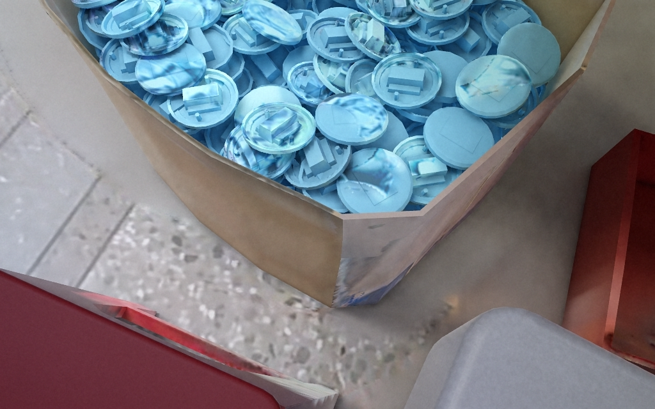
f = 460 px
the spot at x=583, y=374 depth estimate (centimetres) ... 47.1
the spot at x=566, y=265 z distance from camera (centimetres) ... 79.6
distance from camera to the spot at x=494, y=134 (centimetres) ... 68.3
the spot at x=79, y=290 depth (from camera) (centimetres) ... 50.2
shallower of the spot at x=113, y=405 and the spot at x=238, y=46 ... spot at x=113, y=405
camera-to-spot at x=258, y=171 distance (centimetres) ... 55.9
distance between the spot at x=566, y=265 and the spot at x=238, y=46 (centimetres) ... 64.9
